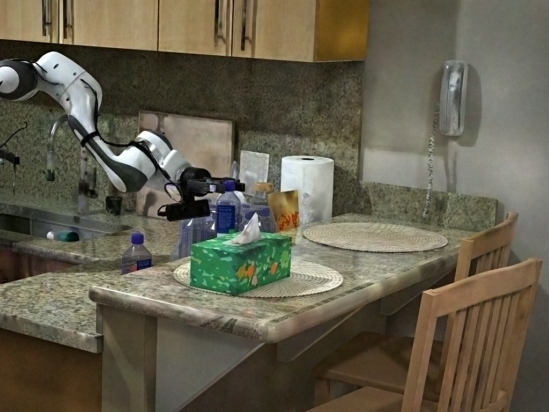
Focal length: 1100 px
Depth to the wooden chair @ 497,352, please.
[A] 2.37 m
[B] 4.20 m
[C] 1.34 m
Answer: A
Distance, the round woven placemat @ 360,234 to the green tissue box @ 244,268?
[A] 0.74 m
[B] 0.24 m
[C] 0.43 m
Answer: A
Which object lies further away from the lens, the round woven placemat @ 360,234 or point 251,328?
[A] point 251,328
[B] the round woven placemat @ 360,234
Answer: B
